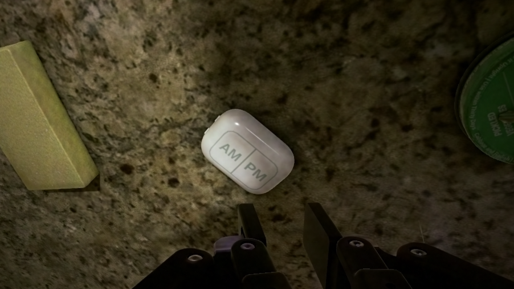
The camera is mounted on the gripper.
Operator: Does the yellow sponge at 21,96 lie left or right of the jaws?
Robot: left
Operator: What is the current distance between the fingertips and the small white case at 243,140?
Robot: 7.3 cm
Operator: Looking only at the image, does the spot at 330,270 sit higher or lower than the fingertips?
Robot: lower
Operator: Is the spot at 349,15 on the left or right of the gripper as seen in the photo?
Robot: right
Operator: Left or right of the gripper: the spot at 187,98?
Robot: left
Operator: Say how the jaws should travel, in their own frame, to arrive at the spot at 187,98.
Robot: 4.5 cm left / 4.6 cm up / 9.9 cm forward
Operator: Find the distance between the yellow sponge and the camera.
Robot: 26.3 cm
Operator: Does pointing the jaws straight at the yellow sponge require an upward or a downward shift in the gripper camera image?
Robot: up
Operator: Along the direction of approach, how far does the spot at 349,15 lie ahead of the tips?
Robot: 5.1 cm
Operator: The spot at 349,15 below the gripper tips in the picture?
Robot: no
